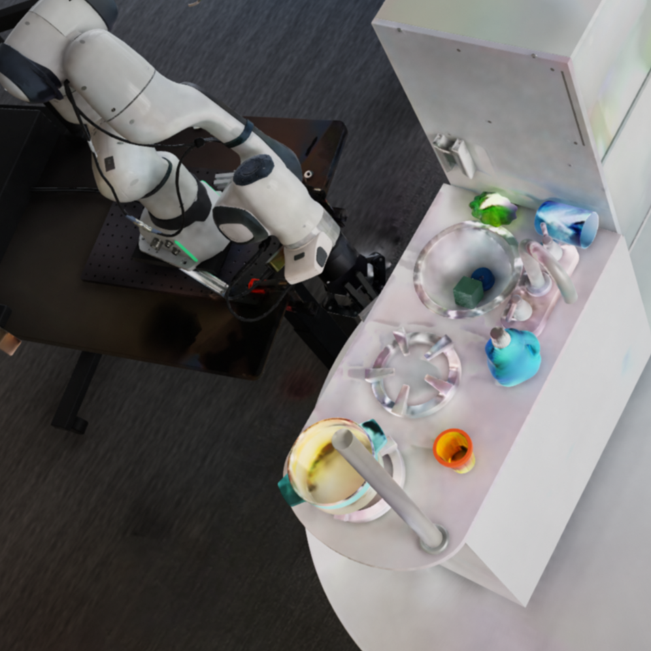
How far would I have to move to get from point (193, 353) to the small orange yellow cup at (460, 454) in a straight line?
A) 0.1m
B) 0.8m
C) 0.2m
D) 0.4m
B)
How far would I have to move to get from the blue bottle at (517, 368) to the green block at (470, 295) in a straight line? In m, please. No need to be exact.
0.2m.
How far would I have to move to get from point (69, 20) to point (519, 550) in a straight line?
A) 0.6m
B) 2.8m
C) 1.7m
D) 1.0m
D)
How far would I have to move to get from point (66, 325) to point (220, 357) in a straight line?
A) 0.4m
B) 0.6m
A)
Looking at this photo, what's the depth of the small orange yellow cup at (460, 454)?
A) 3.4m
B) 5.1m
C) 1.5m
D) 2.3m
C)
